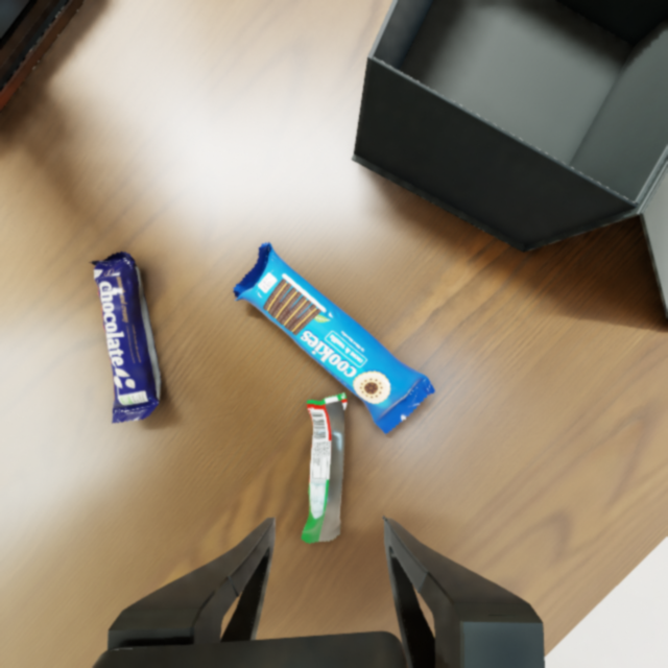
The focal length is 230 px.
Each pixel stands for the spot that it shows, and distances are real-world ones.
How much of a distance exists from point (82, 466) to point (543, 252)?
48.4 cm

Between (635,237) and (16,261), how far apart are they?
0.572 metres

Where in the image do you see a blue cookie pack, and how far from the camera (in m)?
[318, 326], 0.178 m

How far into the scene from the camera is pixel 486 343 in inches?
8.70

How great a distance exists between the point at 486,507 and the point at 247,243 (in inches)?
13.60

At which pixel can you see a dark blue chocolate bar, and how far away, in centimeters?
(126, 355), 19.7 centimeters

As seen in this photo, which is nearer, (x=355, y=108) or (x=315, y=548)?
(x=355, y=108)

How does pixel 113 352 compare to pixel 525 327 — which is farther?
pixel 525 327

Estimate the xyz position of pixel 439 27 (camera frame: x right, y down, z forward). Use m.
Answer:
(0.091, -0.263, 0.200)

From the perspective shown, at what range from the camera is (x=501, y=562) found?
235mm

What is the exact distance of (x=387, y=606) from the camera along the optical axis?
9.34 inches

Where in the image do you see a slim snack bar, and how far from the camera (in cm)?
(324, 415), 19.9 cm

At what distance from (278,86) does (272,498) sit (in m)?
0.382

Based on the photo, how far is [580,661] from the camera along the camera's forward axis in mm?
261

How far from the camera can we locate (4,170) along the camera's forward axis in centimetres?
20.8

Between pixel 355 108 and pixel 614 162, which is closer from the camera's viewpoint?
pixel 614 162

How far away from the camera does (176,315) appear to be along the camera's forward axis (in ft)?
0.713

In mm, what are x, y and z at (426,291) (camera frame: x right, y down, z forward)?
(86, -40, 217)

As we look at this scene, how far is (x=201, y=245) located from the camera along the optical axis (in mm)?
214

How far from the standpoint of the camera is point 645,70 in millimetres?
176
